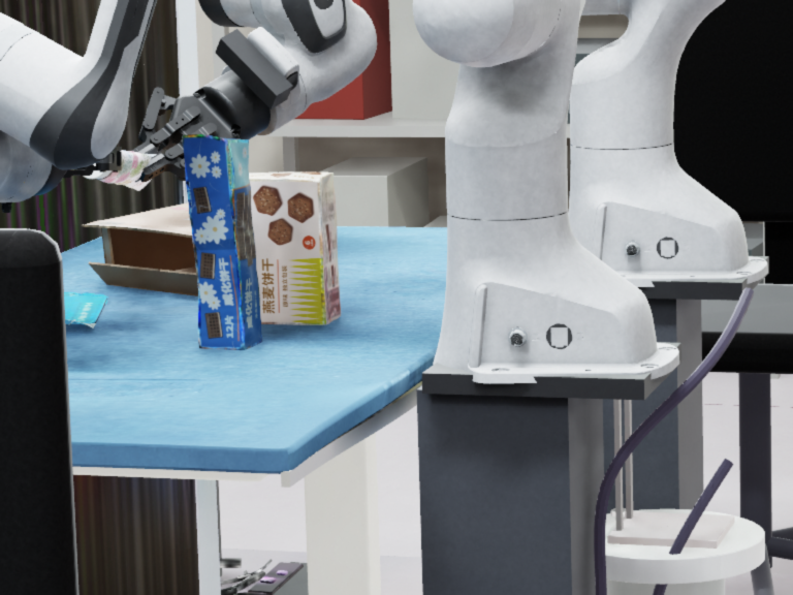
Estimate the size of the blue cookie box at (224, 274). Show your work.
True span ≈ 20.9 cm
Edge pixels: (215, 136), (230, 349)
Span in the image = sqrt((230 - 215)^2 + (349 - 136)^2) = 214 px
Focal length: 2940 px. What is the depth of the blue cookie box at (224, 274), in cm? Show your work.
Distance = focal length * true span / span in the image = 2940 * 20.9 / 214 = 287.1 cm
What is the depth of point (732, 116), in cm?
459.2
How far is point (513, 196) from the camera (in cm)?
262.1
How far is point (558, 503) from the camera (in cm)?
263.9
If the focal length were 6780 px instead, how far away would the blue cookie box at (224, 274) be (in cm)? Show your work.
Distance = focal length * true span / span in the image = 6780 * 20.9 / 214 = 662.2 cm
